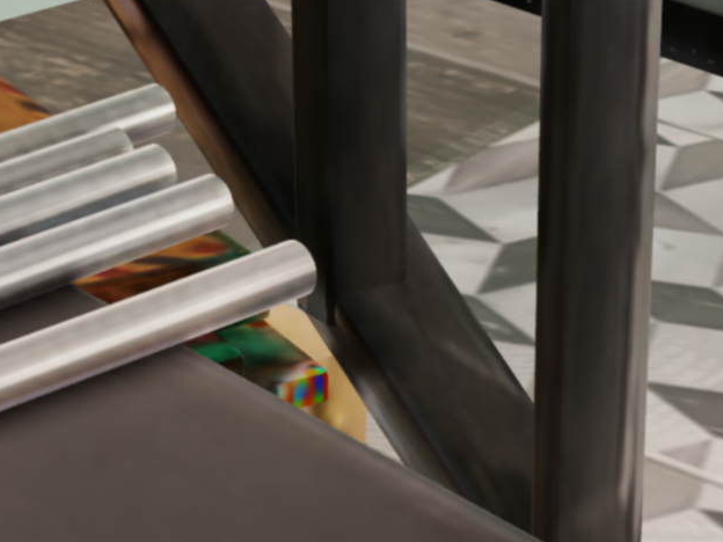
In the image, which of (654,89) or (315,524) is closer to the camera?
(315,524)

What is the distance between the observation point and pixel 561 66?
2.920 ft

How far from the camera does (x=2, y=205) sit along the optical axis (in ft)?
1.732

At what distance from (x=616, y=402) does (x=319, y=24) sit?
5.98 inches

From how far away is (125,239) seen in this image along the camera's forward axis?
52.4cm

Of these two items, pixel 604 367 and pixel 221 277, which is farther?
pixel 604 367

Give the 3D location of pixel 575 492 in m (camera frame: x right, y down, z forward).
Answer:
(0.067, 0.070, 0.959)

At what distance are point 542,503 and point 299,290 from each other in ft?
1.499

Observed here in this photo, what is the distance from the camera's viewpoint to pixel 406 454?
3.284 feet

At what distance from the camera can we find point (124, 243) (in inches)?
20.63

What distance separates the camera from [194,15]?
3.399 feet

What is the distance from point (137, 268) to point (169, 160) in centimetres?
39.1

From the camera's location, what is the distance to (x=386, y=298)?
3.316 feet

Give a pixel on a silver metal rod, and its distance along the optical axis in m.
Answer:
(73, 354), 0.484 m

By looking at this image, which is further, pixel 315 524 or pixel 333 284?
pixel 333 284

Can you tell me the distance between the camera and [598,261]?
92.8 cm

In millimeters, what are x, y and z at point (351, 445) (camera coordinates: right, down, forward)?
(-2, 27, 475)

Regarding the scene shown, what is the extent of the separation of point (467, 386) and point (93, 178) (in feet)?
1.566
